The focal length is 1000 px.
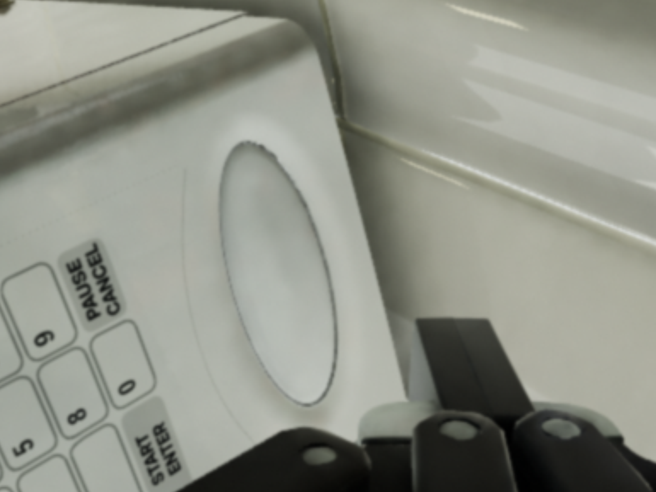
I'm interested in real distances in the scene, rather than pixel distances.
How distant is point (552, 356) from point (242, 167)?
0.283 feet

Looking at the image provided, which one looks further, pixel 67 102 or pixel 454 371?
pixel 67 102

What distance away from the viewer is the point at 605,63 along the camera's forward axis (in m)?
0.19

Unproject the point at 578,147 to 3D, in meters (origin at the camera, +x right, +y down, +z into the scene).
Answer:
(0.051, -0.020, 0.204)

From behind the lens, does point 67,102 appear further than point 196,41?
No

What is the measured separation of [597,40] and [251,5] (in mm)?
107

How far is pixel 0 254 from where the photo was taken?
0.18m

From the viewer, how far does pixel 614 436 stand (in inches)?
5.31

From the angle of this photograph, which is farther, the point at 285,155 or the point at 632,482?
the point at 285,155

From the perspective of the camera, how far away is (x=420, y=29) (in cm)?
22.0

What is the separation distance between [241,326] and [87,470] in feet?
0.15

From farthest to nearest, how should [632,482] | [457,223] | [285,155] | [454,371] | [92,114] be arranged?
[457,223] > [285,155] > [92,114] > [454,371] > [632,482]

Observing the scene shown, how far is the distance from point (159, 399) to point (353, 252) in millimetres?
60

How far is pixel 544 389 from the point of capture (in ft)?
0.80

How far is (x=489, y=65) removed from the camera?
0.21 meters

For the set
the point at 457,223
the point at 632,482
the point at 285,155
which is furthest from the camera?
the point at 457,223

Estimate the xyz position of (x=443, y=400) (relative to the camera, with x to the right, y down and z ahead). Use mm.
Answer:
(16, 22, 139)

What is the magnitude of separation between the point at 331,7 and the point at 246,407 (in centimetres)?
9.6

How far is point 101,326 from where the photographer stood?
7.69 inches

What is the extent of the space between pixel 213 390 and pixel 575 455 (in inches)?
4.31

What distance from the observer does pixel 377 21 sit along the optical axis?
22.9cm

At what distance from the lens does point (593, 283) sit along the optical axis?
0.712 ft

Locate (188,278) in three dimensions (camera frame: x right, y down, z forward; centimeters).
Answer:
(-2.9, 0.7, 20.7)
